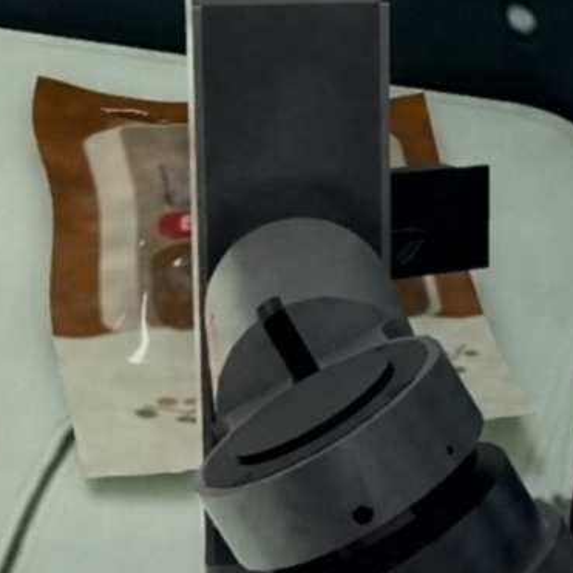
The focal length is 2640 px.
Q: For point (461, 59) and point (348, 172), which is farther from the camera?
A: point (461, 59)
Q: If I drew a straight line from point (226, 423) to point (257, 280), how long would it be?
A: about 3.9 centimeters
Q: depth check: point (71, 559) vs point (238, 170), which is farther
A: point (71, 559)
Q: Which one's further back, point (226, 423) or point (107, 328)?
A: point (107, 328)
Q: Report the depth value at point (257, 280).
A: about 52.9 centimeters
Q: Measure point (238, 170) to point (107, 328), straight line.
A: about 24.0 centimeters
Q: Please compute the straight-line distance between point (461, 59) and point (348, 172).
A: about 37.6 centimeters
